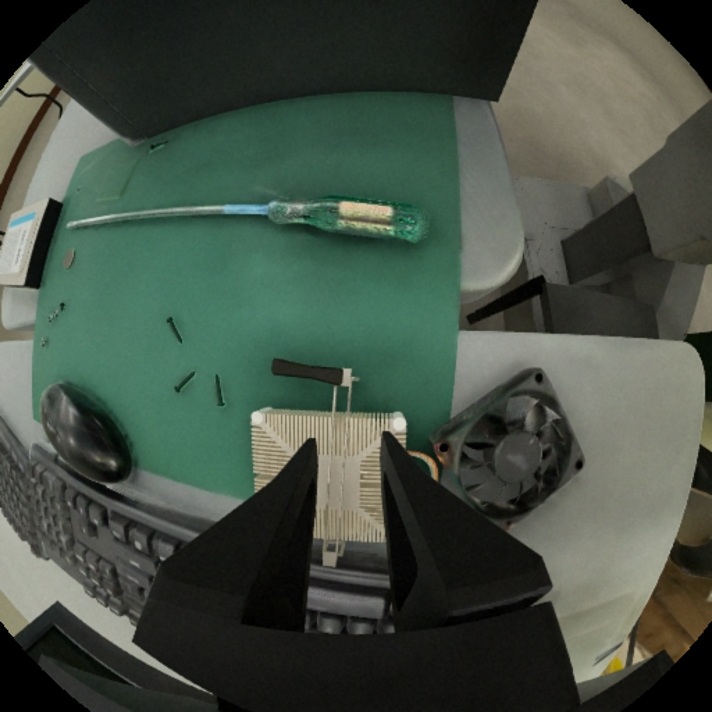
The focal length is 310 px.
[request] What's the z-distance of point x=435, y=18 from the camera?
[reply] 9.7 centimetres from the camera.
[request] The dark grey chair near x=591, y=316 to the small black fan near x=508, y=433, how far?
[reply] 44.9 centimetres or so.
[request] what is distance of the dark grey chair near x=591, y=316 to the camera
[reply] Roughly 42.3 centimetres.
[request] In this picture, how far from the camera is the mounting clip near x=330, y=376?
[reply] Somewhere near 13.5 centimetres.
[request] what is distance between the black computer mouse near x=111, y=463 and the long green-handled screwdriver near x=331, y=209
[reply] Best guess: 22.5 centimetres.
[request] Range to the small black fan near x=508, y=433?
[reply] Maybe 14.4 centimetres.
[request] Farther one, point x=406, y=462 or the hard drive near x=28, y=257?
[reply] The hard drive near x=28, y=257 is the more distant one.
